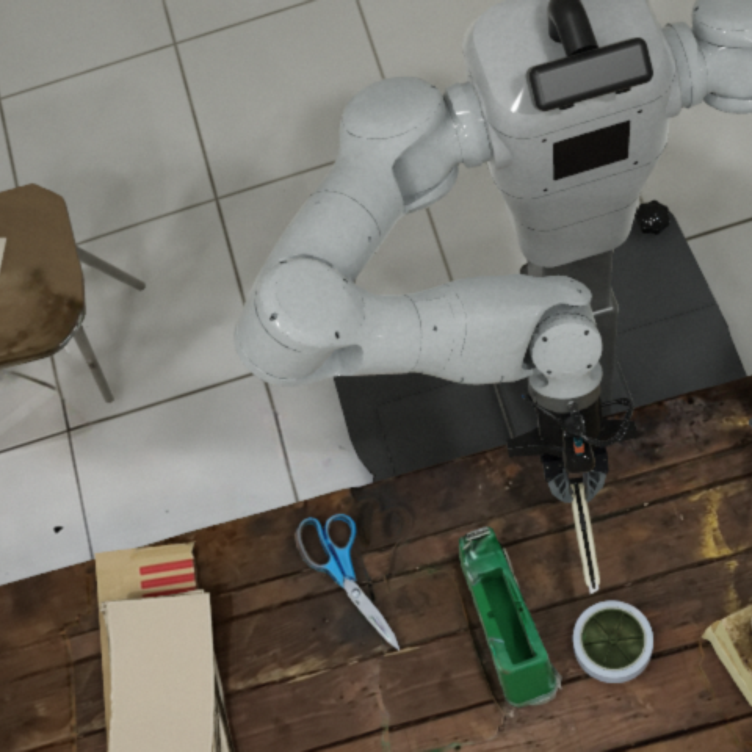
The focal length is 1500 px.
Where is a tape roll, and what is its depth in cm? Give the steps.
Position in the image: (602, 636)
Opposite edges: (613, 600), (613, 682)
Size in pixels = 682 - 600 = 82 px
Actual size ≈ 10.1 cm
Depth = focal length · actual size / size in pixels = 1500 · 10.1 / 82 = 184.8 cm
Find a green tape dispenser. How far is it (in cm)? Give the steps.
Position in the image: (484, 582)
Opposite edges: (466, 534), (540, 704)
Size in pixels = √((540 - 466)² + (704 - 534)²) = 185 px
Actual size ≈ 23.0 cm
Depth = focal length · actual size / size in pixels = 1500 · 23.0 / 185 = 186.5 cm
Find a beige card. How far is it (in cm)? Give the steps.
Position in the image: (149, 707)
Opposite edges: (111, 673), (214, 672)
Size in pixels = √((214 - 111)² + (673 - 672)²) = 103 px
Actual size ≈ 13.3 cm
Depth = focal length · actual size / size in pixels = 1500 · 13.3 / 103 = 193.7 cm
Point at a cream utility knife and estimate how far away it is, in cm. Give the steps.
Position in the image: (589, 547)
Opposite edges: (575, 477), (594, 591)
Size in pixels = √((594 - 575)² + (591 - 477)²) = 116 px
Actual size ≈ 14.0 cm
Depth = focal length · actual size / size in pixels = 1500 · 14.0 / 116 = 181.0 cm
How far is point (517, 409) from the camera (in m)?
2.65
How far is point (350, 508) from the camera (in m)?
1.98
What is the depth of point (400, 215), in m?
1.62
